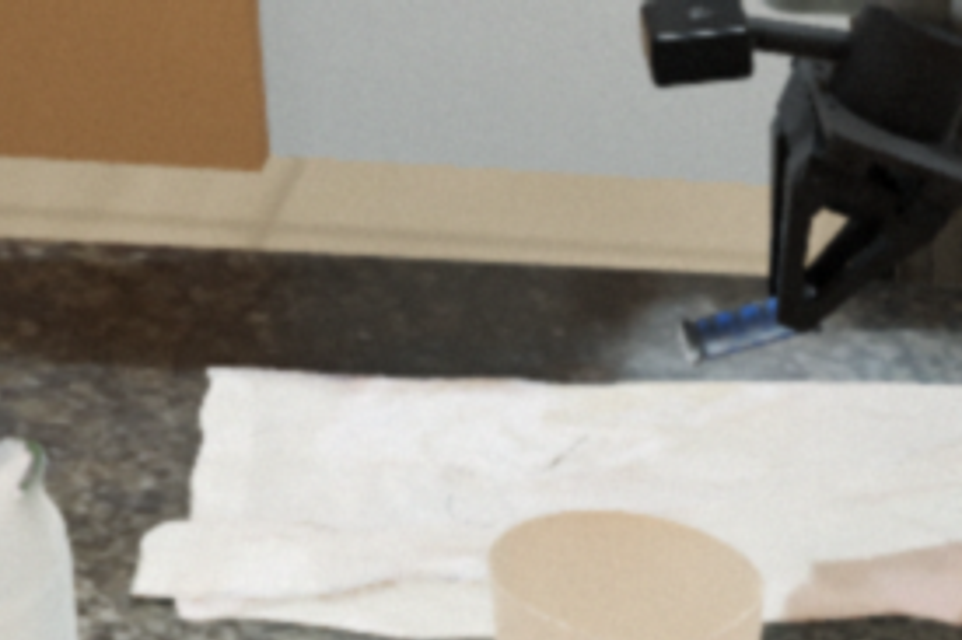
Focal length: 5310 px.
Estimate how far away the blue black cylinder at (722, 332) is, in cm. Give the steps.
Real size ≈ 4.1 cm
Endpoints: (682, 345), (776, 317)
Apparent size = √((776 − 682)² + (345 − 317)²) = 98 px
Distance = focal length × real size ÷ apparent size = 5310 × 4.1 ÷ 98 = 222.2 cm
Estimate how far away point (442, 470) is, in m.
2.425
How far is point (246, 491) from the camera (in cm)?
241.7
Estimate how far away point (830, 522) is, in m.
2.372
